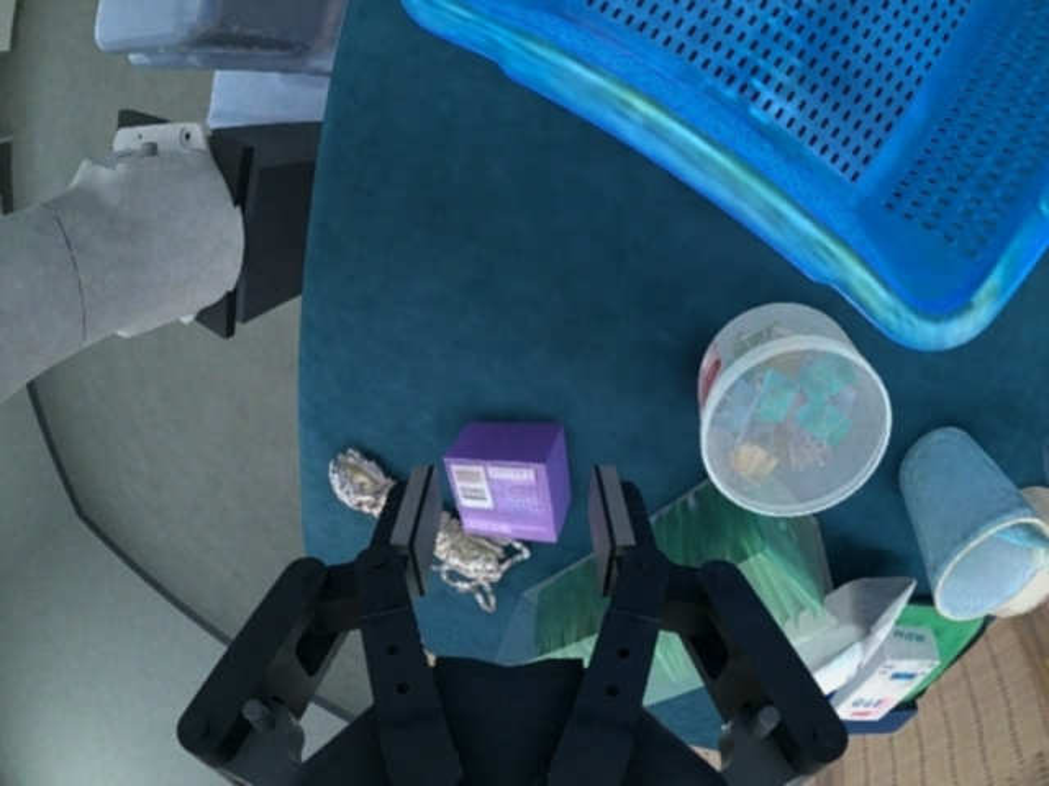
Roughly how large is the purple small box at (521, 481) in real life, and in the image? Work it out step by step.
Real size ≈ 8.4 cm
Opposite edges: (449, 480), (570, 482)
Apparent size = √((570 − 449)² + (482 − 480)²) = 121 px
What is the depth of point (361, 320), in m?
0.335
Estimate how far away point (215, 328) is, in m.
0.374
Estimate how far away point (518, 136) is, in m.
0.248
